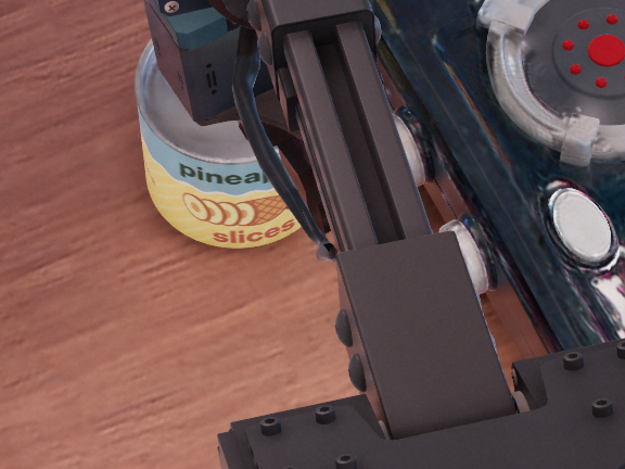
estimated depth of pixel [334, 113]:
0.75 m
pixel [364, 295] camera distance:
0.70 m
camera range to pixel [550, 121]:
1.05 m
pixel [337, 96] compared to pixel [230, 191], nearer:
pixel [337, 96]
